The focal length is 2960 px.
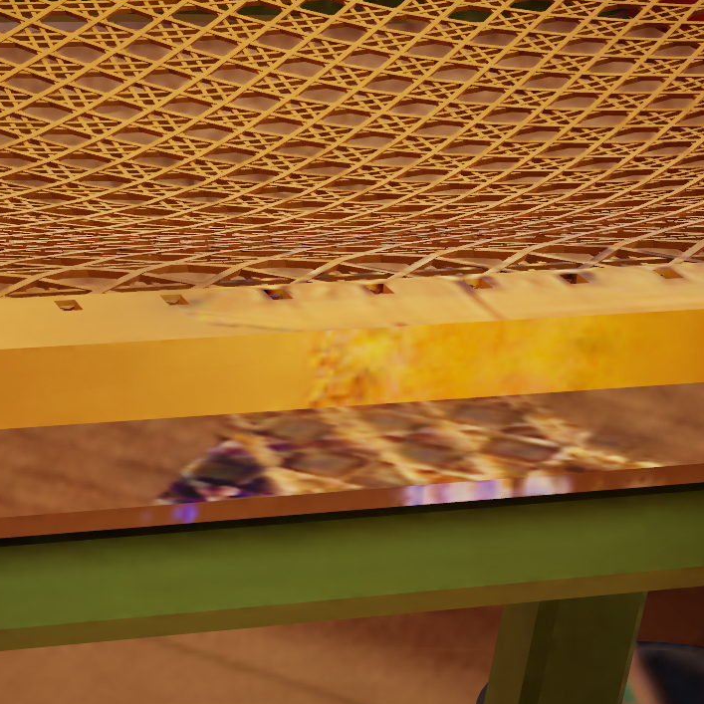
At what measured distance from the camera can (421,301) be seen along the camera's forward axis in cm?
49.8

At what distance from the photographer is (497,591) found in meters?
0.57

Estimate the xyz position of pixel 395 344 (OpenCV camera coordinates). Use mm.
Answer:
(7, -1, 485)

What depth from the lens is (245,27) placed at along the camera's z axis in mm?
790

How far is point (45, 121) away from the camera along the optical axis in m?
0.72

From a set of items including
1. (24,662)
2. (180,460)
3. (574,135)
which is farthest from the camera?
(24,662)

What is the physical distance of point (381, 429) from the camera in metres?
0.56

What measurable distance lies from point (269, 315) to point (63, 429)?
7.7cm

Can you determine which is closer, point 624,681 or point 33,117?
point 33,117

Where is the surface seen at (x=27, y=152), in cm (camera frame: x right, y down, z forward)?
(-7.7, -4.7, 70.3)

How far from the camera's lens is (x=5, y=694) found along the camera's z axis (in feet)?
4.84

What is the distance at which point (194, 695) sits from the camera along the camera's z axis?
1.49 m

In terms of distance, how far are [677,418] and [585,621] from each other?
47.8 cm

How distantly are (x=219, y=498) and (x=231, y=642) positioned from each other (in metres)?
1.04

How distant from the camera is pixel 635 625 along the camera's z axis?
105.5 centimetres

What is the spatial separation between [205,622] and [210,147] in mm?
197

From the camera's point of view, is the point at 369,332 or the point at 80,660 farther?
the point at 80,660

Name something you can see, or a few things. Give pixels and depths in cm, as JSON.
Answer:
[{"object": "armchair", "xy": [536, 343], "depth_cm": 49.4}]
